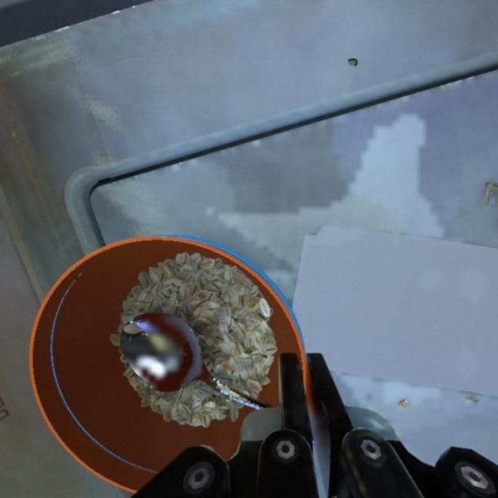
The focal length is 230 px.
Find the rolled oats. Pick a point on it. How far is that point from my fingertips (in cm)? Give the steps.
Where the fingertips would meet: at (300, 374), depth ≈ 9.9 cm
Rolled oats: at (208, 267), depth ≈ 13.3 cm
Forward = object depth − fingertip depth = 13.3 − 9.9 = 3.4 cm
Right of the fingertips ≈ -4.7 cm
Down from the fingertips ≈ -4.3 cm
Straight-line distance = √(forward² + right² + down²) = √(3.4² + (-4.7)² + (-4.3)²) = 7.2 cm
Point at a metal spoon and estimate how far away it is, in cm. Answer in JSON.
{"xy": [179, 356], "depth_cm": 13.3}
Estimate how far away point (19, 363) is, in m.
0.117
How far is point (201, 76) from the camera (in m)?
0.141
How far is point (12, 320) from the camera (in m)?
0.117
